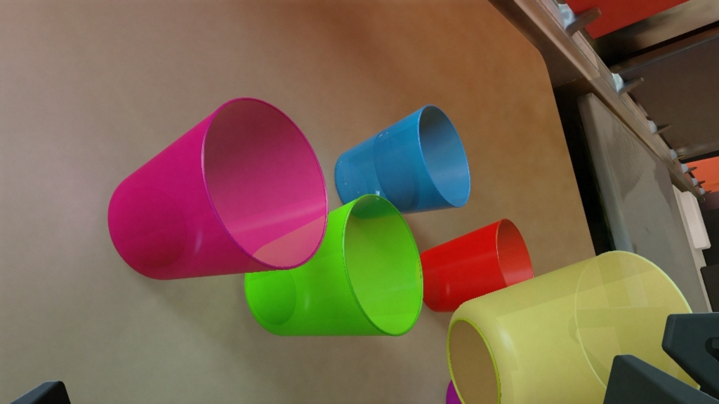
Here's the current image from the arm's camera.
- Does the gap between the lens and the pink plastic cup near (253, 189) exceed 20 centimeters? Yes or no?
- yes
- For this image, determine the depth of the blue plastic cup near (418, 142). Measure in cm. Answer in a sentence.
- The depth of the blue plastic cup near (418, 142) is 38.5 centimeters.
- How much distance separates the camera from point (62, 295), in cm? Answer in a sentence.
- Point (62, 295) sits 24.9 centimeters from the camera.
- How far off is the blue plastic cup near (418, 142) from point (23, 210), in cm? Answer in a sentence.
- The direct distance between point (23, 210) and the blue plastic cup near (418, 142) works out to 23.4 centimeters.
